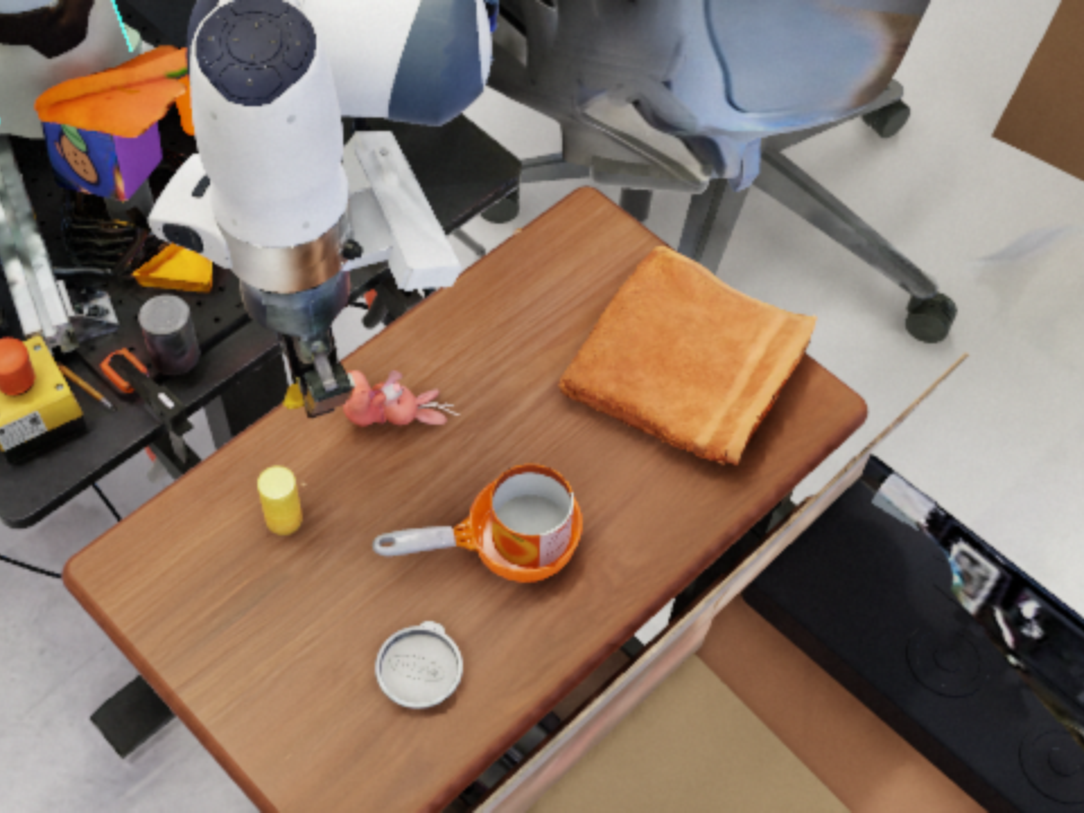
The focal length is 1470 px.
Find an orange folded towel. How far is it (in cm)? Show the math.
Pixel: (662, 330)
Opposite edges: (600, 314), (776, 395)
Apparent size = sqrt((776 - 600)^2 + (395 - 314)^2) = 194 px
Actual size: about 16.9 cm
Distance = focal length * actual size / apparent size = 1470 * 16.9 / 194 = 128.1 cm
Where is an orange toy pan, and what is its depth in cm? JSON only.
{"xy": [412, 538], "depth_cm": 113.8}
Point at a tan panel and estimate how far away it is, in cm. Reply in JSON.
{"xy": [647, 741], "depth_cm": 122.0}
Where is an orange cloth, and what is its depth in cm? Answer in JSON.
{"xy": [138, 75], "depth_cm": 132.1}
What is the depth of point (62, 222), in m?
1.362
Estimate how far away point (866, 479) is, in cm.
130.8
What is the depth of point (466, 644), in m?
1.133
